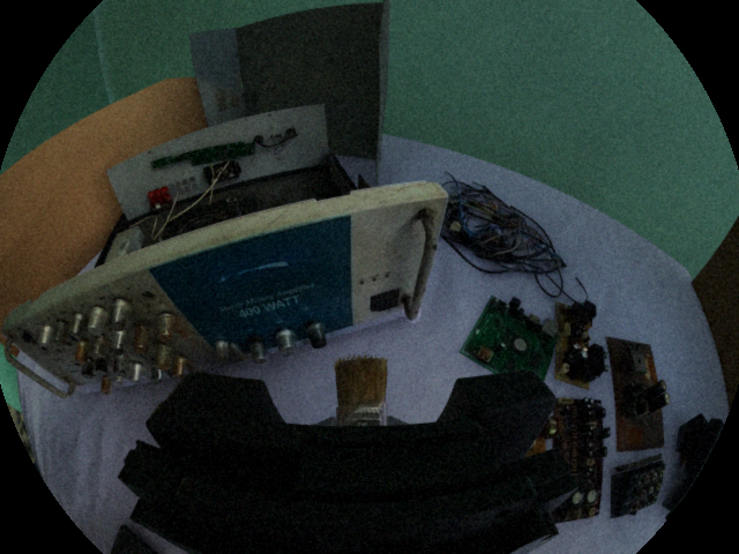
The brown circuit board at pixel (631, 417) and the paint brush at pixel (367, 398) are 318 mm apart.
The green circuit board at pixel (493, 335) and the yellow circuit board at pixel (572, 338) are 110 mm apart.
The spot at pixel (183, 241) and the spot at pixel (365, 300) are 149 mm apart.
